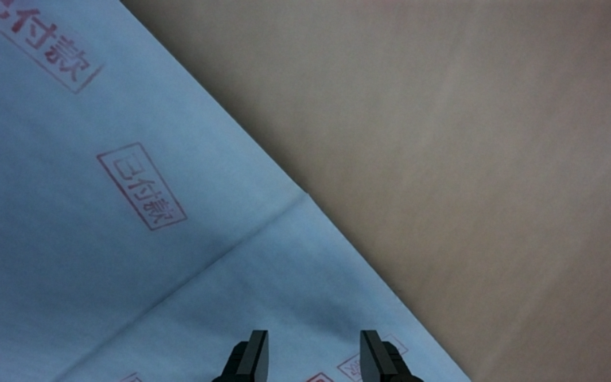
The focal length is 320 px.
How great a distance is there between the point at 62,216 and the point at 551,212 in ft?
0.684

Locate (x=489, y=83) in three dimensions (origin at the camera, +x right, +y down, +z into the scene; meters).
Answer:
(0.072, -0.042, 0.123)

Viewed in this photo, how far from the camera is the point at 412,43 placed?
0.386ft

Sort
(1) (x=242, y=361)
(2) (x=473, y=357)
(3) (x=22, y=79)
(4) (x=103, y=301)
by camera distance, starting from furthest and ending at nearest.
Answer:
(2) (x=473, y=357) → (4) (x=103, y=301) → (1) (x=242, y=361) → (3) (x=22, y=79)

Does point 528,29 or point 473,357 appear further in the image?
point 473,357

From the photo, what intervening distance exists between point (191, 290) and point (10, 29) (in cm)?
11.8

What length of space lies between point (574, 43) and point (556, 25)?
1.1cm

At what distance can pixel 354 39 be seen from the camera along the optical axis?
0.384 feet

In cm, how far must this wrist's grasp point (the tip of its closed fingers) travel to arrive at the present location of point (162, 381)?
9.4

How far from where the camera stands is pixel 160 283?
0.149 metres

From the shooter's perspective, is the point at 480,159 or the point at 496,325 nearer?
the point at 480,159

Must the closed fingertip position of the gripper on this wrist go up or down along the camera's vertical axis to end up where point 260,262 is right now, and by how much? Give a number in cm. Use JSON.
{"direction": "up", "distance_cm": 4.2}

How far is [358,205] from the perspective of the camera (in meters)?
0.142

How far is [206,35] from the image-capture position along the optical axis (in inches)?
4.58

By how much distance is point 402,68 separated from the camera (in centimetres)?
12.1

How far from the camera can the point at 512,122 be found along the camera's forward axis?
0.423ft

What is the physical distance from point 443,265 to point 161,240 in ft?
0.431

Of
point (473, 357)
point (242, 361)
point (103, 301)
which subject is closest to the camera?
point (242, 361)

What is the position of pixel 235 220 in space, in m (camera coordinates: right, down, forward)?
(-0.030, 0.013, 0.136)

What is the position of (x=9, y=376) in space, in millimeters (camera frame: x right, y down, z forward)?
(-156, 98, 168)

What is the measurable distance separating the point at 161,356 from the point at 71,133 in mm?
123

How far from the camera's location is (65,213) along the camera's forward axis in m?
0.124

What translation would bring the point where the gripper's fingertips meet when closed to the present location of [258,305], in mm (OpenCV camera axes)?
(-28, -18, 12)

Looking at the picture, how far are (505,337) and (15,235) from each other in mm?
237

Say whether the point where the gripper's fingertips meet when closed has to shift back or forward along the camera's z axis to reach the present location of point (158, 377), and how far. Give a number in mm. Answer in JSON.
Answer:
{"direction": "forward", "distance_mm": 30}

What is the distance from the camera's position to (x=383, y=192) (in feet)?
0.459
